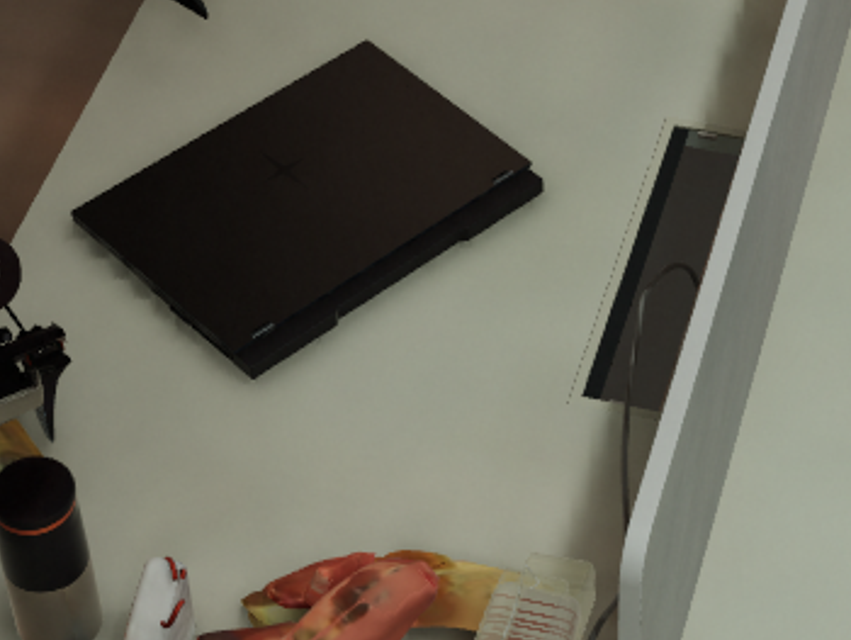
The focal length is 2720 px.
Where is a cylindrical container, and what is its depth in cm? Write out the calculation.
Location: (30, 487)
Edge pixels: (2, 565), (89, 546)
Apparent span = sqrt((89 - 2)^2 + (565 - 546)^2) = 89 px
Real span: about 6.8 cm
Depth = focal length * real span / apparent span = 2720 * 6.8 / 89 = 207.8 cm
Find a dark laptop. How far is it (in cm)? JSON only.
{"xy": [387, 176], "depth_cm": 257.8}
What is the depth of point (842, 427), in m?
2.448
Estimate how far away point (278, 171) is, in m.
2.574
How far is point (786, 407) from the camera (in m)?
2.458
